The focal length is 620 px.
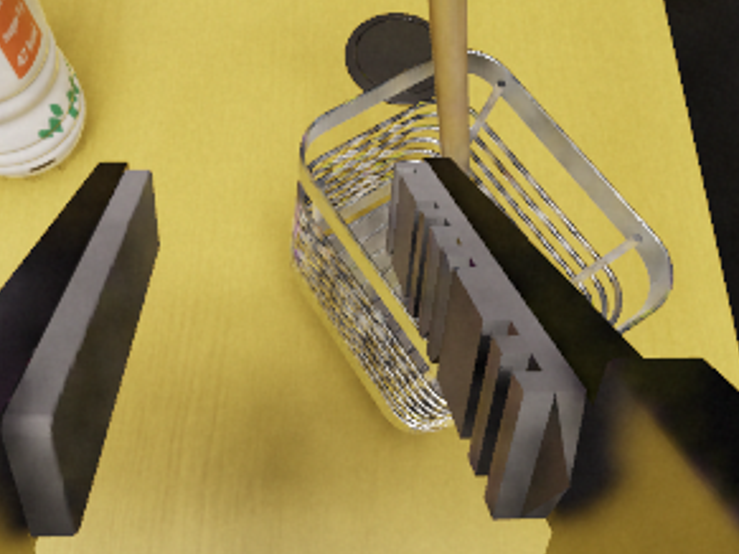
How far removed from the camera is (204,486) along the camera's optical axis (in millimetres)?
243

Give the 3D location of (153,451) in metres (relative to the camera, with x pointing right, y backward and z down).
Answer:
(-0.088, -0.244, 0.071)

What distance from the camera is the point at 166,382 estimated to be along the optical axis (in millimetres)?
253

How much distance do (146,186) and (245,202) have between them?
0.732 ft

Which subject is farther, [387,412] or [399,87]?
[387,412]

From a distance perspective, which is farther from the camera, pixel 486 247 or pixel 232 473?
pixel 232 473

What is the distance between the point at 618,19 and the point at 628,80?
0.040 m

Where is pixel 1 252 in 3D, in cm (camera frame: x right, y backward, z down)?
(-16.6, -25.9, -1.1)

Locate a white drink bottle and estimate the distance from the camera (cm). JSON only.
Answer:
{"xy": [6, 113], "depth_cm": 22.6}

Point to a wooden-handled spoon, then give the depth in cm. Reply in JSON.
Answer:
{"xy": [445, 31], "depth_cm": 18.8}

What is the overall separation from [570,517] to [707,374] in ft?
0.043

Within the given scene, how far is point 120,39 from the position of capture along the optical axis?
12.05 inches

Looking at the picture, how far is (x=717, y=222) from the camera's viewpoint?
36.57 inches

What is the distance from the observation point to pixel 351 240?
0.177 meters

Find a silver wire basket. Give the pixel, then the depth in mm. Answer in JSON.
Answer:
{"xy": [374, 296], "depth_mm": 272}

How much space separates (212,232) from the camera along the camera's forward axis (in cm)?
27.9

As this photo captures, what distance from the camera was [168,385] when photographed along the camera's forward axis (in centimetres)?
25.3

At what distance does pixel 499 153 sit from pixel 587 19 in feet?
0.339

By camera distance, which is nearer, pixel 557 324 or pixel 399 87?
pixel 557 324

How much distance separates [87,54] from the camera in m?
0.300
